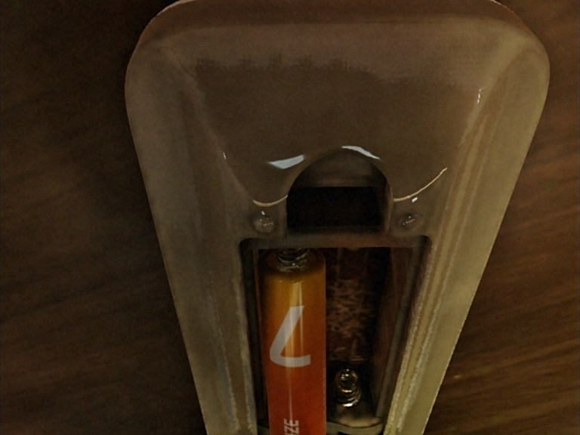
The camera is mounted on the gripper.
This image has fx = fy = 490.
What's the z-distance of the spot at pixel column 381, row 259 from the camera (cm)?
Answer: approx. 7.8 centimetres
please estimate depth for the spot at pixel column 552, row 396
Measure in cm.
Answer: approx. 12.9 centimetres
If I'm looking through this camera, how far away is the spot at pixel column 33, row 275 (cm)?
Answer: approx. 9.7 centimetres
